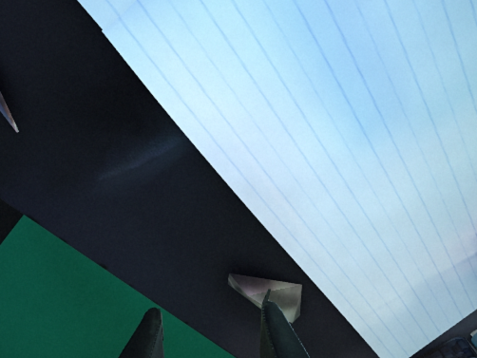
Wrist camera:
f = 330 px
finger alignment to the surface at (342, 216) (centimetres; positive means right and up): 5, 0
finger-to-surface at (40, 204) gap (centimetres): 11
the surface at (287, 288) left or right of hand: right
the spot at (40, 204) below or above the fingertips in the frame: above
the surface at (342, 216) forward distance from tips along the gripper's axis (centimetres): 5
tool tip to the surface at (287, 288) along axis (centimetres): 7
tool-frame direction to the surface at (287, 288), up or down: down
